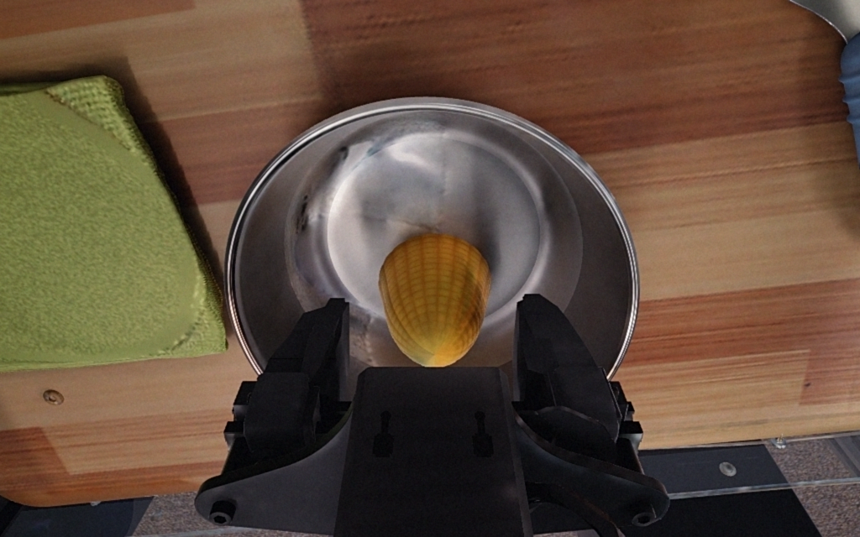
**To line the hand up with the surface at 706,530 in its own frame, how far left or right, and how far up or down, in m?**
right 0.225 m; down 0.325 m

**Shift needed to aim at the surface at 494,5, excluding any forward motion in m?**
right 0.018 m; up 0.085 m

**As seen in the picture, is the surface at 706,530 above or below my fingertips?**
below

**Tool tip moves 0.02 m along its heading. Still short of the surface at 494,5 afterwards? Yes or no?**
yes

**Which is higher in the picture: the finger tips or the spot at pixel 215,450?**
the finger tips

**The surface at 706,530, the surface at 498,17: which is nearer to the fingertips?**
the surface at 498,17

